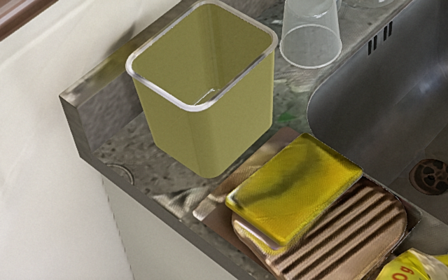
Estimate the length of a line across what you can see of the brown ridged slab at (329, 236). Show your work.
True size ~ 14.6 cm
Endpoints: (256, 256), (406, 215)
Apparent size = sqrt((406 - 256)**2 + (256 - 215)**2) = 156 px
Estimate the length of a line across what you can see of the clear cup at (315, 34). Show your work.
True size ~ 6.3 cm
Endpoints: (282, 34), (339, 34)
Apparent size = 339 - 282 = 57 px
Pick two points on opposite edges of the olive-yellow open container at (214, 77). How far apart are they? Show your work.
True size ~ 16.2 cm
Endpoints: (152, 136), (268, 26)
Apparent size = sqrt((268 - 152)**2 + (136 - 26)**2) = 160 px
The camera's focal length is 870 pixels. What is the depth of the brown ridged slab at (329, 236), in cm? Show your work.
Distance = focal length * true size / apparent size = 870 * 14.6 / 156 = 81.4 cm
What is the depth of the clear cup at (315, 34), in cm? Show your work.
Distance = focal length * true size / apparent size = 870 * 6.3 / 57 = 96.2 cm
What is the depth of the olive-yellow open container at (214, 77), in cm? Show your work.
Distance = focal length * true size / apparent size = 870 * 16.2 / 160 = 88.1 cm
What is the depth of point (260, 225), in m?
0.779
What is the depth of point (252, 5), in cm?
100.5
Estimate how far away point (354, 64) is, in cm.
103.2
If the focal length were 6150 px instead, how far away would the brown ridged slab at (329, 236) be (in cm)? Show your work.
Distance = focal length * true size / apparent size = 6150 * 14.6 / 156 = 575.6 cm
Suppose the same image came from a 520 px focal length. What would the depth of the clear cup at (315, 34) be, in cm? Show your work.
Distance = focal length * true size / apparent size = 520 * 6.3 / 57 = 57.5 cm
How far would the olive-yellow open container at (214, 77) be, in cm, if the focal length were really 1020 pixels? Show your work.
Distance = focal length * true size / apparent size = 1020 * 16.2 / 160 = 103.3 cm
